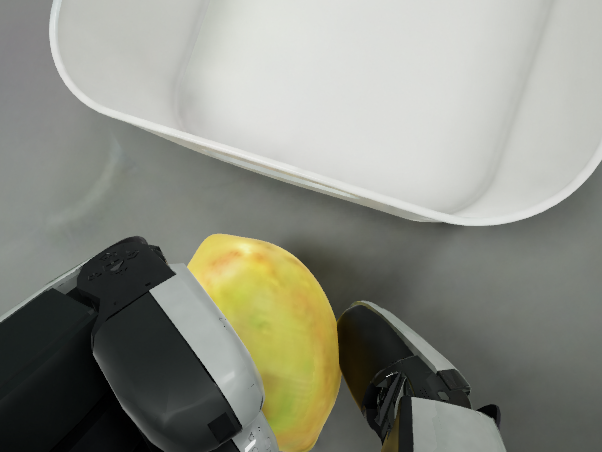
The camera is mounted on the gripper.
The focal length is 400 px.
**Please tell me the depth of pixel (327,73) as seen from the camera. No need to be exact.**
9in.

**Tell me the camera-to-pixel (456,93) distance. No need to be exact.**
Depth: 8in.

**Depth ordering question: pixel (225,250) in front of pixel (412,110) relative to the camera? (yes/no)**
Yes

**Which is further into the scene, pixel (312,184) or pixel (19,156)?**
My answer is pixel (19,156).

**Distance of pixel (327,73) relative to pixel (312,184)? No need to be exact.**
I'd say 3in.

